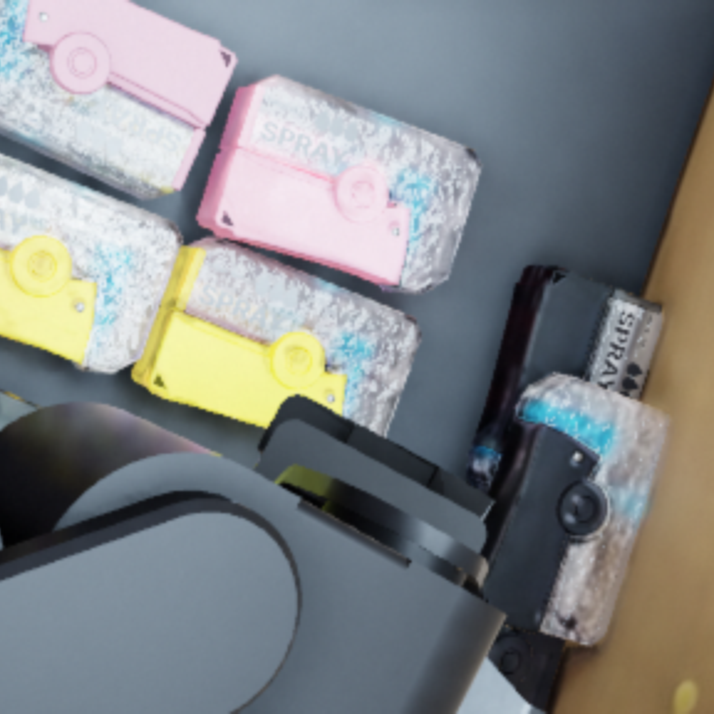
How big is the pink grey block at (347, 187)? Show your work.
True size ~ 9.2 cm
Edges: (221, 146), (463, 226)
Size in the image = sqrt((463 - 221)**2 + (226 - 146)**2) = 255 px
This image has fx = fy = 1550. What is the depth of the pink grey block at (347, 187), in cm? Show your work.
Depth = focal length * true size / size in the image = 1550 * 9.2 / 255 = 55.9 cm
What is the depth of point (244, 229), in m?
0.529
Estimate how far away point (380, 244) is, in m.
0.547
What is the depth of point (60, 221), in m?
0.509
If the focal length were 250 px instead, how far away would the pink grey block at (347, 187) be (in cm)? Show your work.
Depth = focal length * true size / size in the image = 250 * 9.2 / 255 = 9.0 cm
